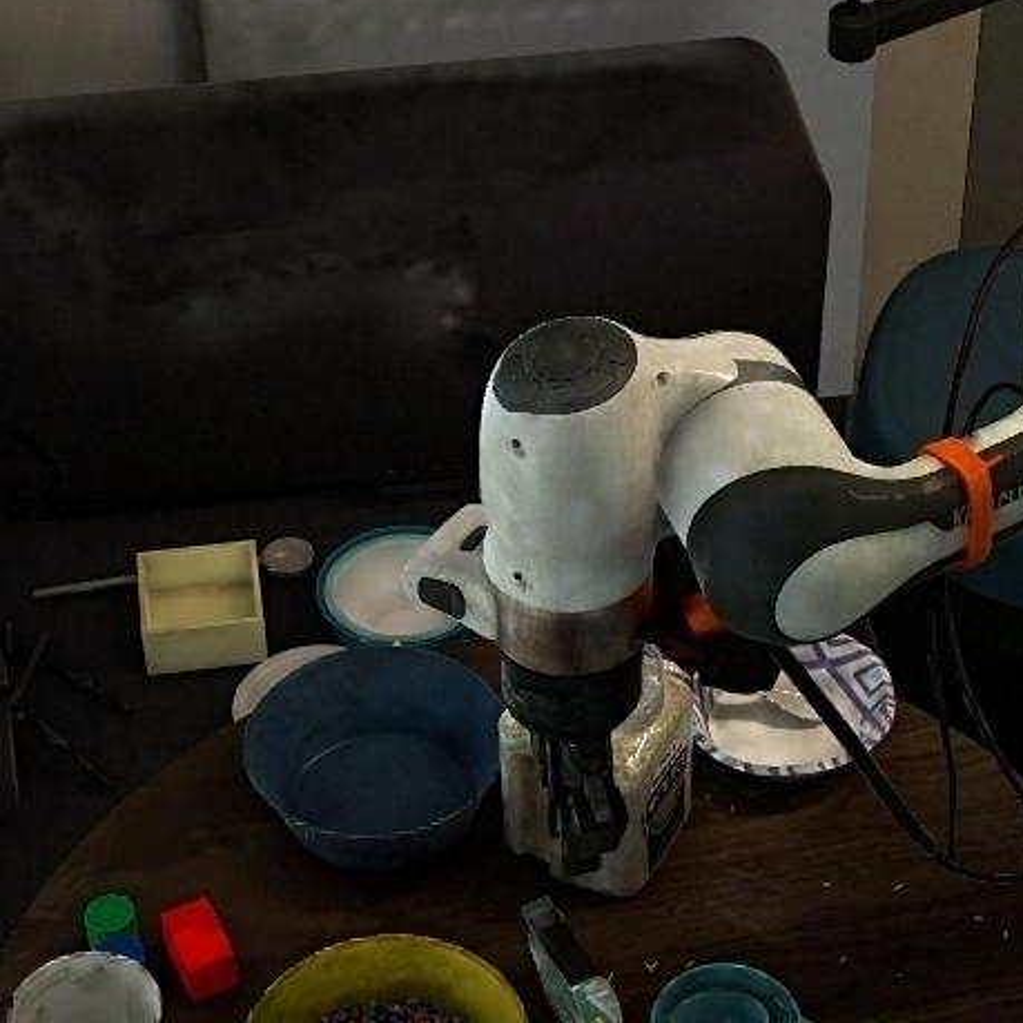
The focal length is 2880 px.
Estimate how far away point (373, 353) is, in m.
3.076
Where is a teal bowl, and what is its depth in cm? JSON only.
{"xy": [351, 642], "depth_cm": 293.6}
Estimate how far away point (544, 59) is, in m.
3.123
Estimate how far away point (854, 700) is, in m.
2.006
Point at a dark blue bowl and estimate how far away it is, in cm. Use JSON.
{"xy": [330, 747], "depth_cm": 197.0}
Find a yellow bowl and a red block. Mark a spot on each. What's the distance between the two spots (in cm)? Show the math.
Yellow bowl: pixel (451, 983), depth ≈ 177.2 cm
Red block: pixel (208, 977), depth ≈ 180.3 cm
Gap across the image ≈ 15.5 cm
Depth gap = 180.3 − 177.2 = 3.1 cm
Total distance = √(gap across the image² + depth gap²) = √(15.5² + 3.1²) = 15.8 cm
